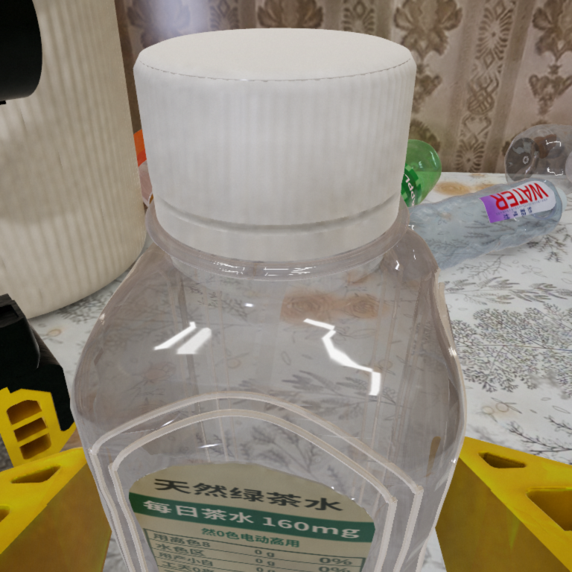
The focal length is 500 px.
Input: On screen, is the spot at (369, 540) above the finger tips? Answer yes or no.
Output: No.
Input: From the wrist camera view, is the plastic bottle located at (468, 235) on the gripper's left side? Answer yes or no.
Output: No.
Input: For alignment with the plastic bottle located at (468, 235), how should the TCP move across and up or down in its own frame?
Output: Right: 149 mm and down: 61 mm.
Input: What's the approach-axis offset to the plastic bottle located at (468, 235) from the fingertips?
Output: 280 mm.
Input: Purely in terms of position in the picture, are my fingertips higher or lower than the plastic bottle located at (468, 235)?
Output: Lower.
